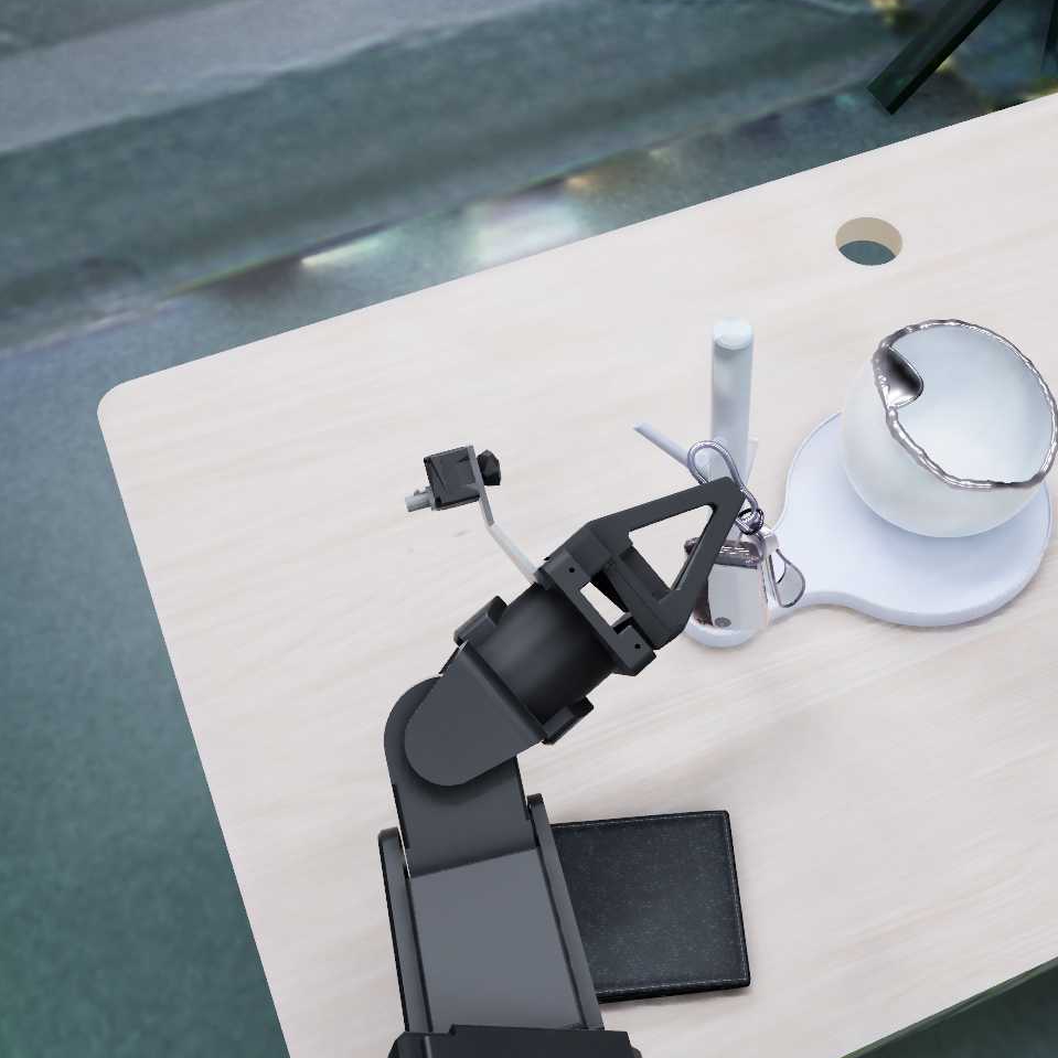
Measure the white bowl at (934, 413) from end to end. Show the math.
Physical size: about 13.9 cm
Edge pixels: (893, 523), (1004, 337)
Size in the image = sqrt((1004 - 893)^2 + (523 - 337)^2) = 217 px
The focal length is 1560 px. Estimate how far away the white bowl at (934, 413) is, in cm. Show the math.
Depth = focal length * physical size / size in the image = 1560 * 13.9 / 217 = 99.9 cm
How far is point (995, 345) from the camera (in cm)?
97.1
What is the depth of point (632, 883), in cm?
84.3
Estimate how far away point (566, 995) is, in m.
0.62
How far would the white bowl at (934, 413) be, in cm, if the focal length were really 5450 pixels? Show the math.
Depth = focal length * physical size / size in the image = 5450 * 13.9 / 217 = 349.1 cm
